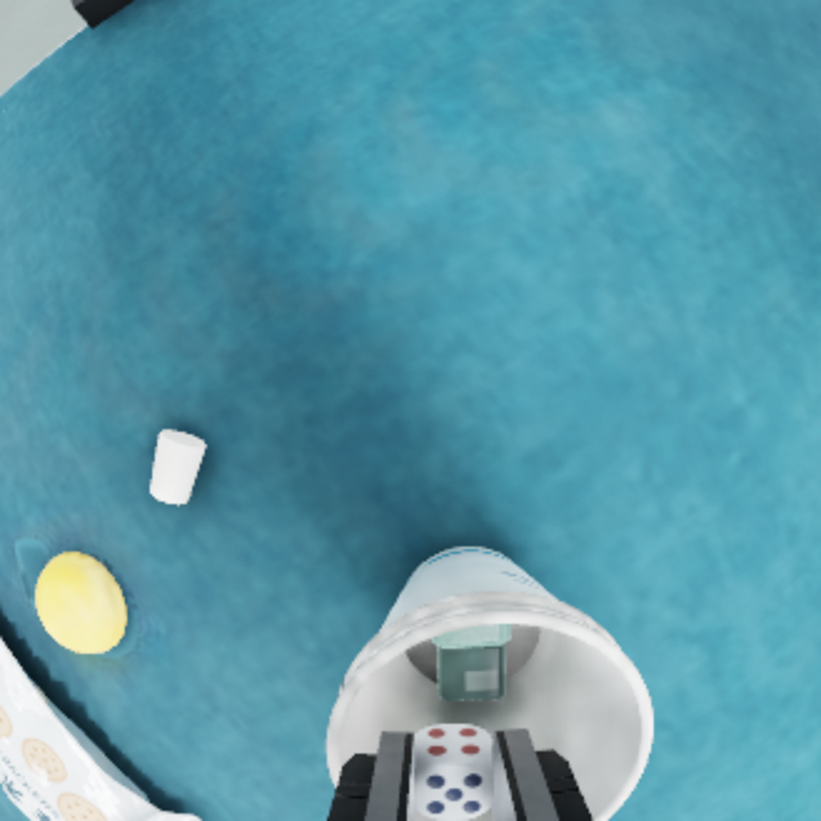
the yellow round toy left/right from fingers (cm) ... left by 15
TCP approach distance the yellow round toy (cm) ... 9
